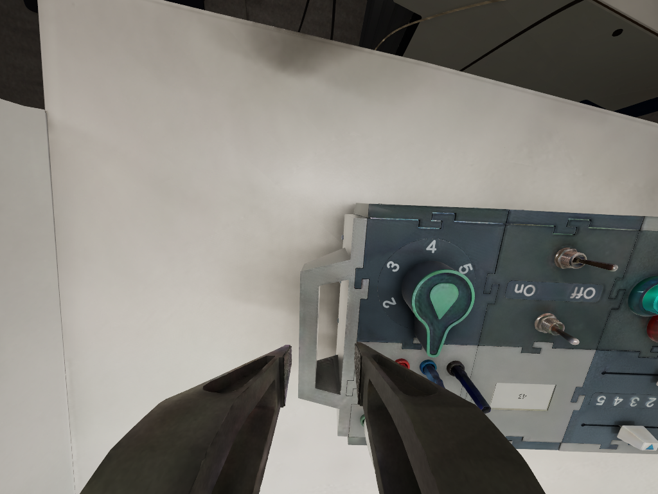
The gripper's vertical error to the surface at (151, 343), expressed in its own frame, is 78 mm down.
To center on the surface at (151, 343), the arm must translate left.
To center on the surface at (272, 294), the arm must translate left.
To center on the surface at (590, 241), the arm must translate right.
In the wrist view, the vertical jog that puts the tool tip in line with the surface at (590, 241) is 63 mm up.
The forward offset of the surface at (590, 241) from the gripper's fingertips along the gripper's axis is 35 mm.
